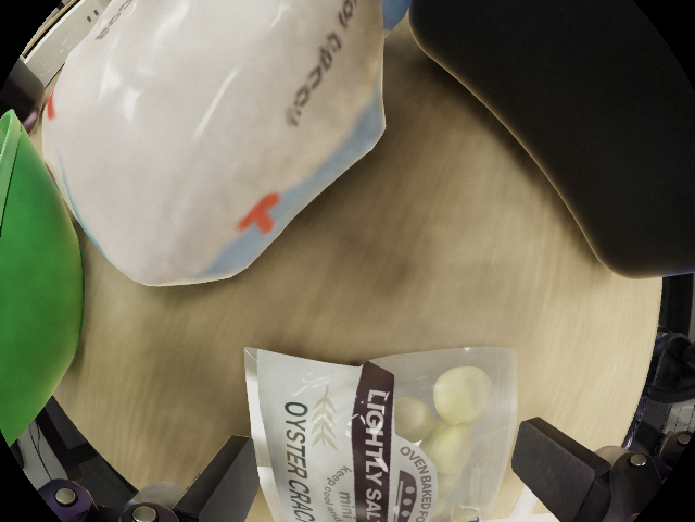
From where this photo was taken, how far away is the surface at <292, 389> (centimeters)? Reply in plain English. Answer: From the lens, the surface at <292, 389> is about 7.0 cm away.
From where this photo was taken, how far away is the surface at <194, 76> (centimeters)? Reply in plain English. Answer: From the lens, the surface at <194, 76> is about 3.2 cm away.
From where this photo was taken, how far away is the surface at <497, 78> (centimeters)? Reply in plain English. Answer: From the lens, the surface at <497, 78> is about 7.0 cm away.
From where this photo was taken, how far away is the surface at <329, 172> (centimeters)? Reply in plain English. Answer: From the lens, the surface at <329, 172> is about 7.2 cm away.
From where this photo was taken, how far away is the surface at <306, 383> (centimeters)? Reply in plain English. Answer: From the lens, the surface at <306, 383> is about 7.0 cm away.
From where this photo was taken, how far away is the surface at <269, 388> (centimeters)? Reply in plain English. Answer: From the lens, the surface at <269, 388> is about 7.2 cm away.
